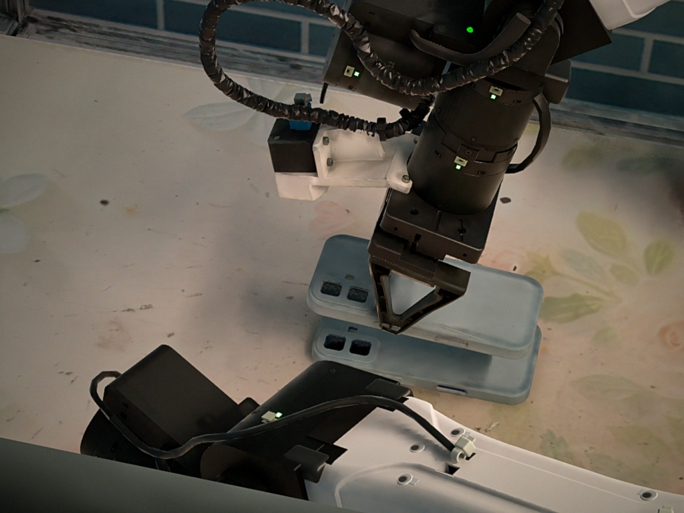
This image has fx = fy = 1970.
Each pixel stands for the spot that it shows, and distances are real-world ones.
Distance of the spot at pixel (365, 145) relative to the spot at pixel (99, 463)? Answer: Roughly 115 cm
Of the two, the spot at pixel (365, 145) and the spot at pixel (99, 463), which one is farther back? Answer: The spot at pixel (365, 145)
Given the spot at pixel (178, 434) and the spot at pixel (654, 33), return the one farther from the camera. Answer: The spot at pixel (654, 33)
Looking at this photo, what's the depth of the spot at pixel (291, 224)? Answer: Roughly 143 cm
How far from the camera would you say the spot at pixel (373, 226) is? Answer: Roughly 144 cm
